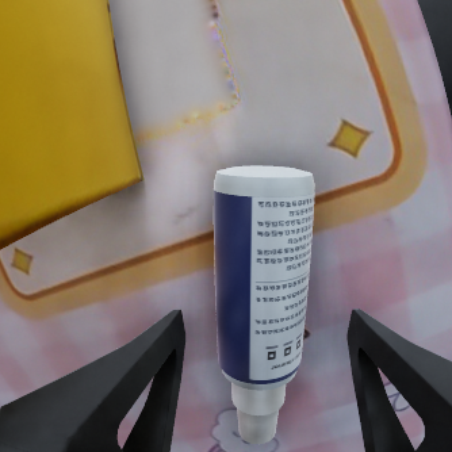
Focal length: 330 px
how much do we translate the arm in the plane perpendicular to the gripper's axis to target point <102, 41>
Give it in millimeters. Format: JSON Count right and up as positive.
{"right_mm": -56, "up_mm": 100}

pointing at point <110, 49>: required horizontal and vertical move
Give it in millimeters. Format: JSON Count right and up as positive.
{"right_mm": -56, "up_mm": 97}

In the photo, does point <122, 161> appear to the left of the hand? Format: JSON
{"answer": true}

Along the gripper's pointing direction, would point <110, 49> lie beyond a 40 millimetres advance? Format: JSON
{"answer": false}

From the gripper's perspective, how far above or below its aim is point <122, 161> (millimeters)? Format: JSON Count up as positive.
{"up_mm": 58}

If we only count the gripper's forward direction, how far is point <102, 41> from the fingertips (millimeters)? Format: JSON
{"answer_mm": 20}

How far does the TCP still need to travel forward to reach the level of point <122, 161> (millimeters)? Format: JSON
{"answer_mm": 10}

